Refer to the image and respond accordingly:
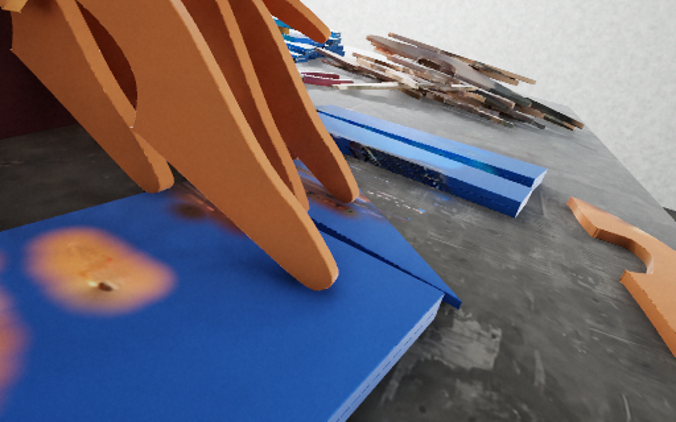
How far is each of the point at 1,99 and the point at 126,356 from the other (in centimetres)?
25.3

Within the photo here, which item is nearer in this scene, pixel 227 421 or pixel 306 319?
pixel 227 421

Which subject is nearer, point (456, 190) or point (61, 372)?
point (61, 372)

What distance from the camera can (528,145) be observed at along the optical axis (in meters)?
0.701

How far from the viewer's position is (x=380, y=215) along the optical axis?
0.321 m

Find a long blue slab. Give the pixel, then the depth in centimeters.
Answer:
(391, 158), 42.9 centimeters

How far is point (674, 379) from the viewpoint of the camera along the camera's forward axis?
0.235 metres

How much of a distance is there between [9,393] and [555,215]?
1.420ft

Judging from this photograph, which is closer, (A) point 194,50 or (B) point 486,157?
(A) point 194,50

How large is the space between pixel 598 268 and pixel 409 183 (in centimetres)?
16.9

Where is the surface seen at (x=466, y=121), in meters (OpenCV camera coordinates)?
(0.225, -0.155, 0.764)

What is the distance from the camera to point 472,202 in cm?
40.9

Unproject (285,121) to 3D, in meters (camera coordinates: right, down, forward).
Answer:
(-0.039, -0.066, 0.325)

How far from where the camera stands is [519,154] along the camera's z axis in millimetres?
628

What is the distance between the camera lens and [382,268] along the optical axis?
0.234 meters

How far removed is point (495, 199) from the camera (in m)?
0.397

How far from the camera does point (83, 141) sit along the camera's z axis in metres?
0.337

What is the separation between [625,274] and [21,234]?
37.6cm
